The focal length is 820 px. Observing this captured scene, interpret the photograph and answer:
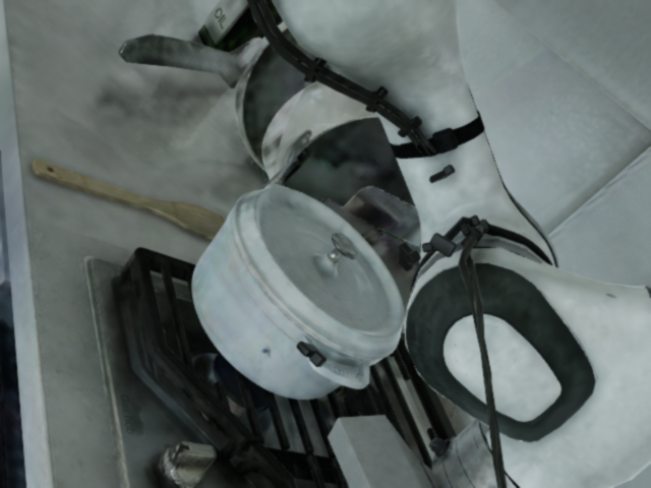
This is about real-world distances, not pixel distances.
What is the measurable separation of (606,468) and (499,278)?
0.129 metres

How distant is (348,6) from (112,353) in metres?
0.524

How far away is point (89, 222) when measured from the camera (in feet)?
3.199

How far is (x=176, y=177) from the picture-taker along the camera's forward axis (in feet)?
3.885

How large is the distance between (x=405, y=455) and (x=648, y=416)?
0.478 ft

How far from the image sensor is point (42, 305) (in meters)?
0.830

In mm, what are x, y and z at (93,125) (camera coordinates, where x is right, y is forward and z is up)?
(-318, 1128, 162)

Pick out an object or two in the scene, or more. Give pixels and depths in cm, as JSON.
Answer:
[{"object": "wooden spatula", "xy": [204, 218], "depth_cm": 114.4}, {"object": "hob grate", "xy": [166, 356], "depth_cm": 83.1}, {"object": "cookware", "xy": [314, 268], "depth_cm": 90.9}, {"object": "light blue lidded pot", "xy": [229, 286], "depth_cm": 85.6}, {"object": "hob knob", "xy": [175, 466], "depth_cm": 75.3}]

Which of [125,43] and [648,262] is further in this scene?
[125,43]

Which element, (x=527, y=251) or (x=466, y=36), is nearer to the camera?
(x=527, y=251)

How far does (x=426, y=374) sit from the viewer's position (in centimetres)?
48.3

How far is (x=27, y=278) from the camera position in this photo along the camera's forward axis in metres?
0.850

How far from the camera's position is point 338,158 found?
1.363m

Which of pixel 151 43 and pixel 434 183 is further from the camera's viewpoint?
pixel 151 43

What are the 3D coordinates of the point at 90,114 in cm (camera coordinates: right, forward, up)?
(-32.6, 114.3, 18.0)

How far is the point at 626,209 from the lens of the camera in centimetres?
108.4

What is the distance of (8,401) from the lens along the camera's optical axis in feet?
2.727
